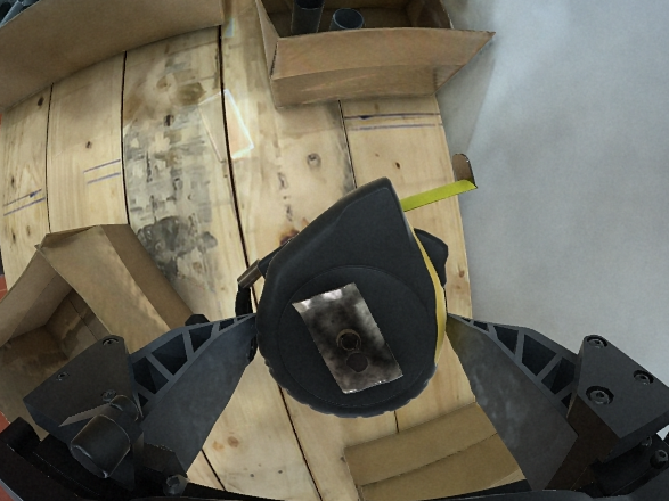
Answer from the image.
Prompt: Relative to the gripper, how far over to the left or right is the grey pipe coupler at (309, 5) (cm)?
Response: Estimate: 4.3 cm left.

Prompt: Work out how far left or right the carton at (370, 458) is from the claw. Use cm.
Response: Maybe 2.0 cm right.

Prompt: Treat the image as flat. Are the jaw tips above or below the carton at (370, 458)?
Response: The jaw tips appear above the carton at (370, 458) in the image.

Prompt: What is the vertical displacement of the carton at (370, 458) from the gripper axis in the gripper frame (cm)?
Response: Nudge it 22.2 cm down.

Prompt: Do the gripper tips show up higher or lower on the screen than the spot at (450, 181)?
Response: The gripper tips are lower in the shot.

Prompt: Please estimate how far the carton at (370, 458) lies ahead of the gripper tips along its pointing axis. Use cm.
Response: Around 10.0 cm to go.

